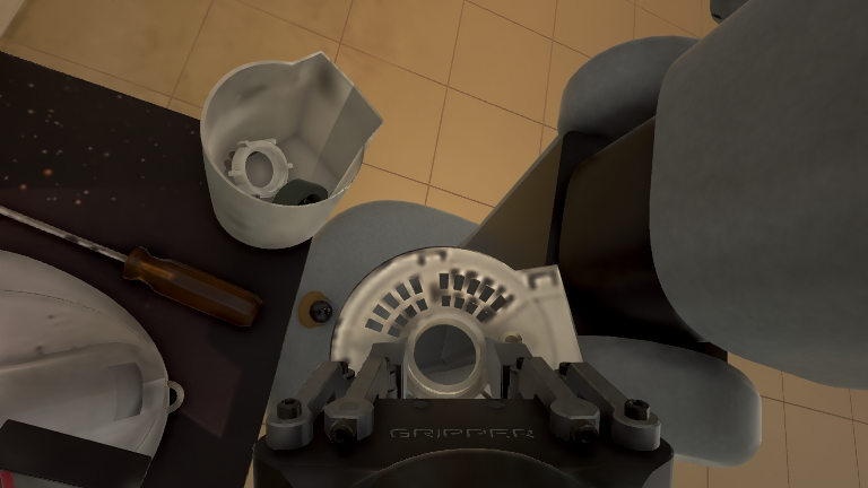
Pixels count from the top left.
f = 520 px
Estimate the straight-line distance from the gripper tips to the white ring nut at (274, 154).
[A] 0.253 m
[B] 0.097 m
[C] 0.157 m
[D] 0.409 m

[A]

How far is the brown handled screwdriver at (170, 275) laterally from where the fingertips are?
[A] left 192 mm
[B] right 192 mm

[A]

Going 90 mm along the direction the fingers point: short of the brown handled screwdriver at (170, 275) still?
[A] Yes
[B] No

[A]

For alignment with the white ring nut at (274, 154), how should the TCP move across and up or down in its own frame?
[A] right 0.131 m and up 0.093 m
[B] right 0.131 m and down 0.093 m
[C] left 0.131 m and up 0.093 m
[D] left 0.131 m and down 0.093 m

[C]

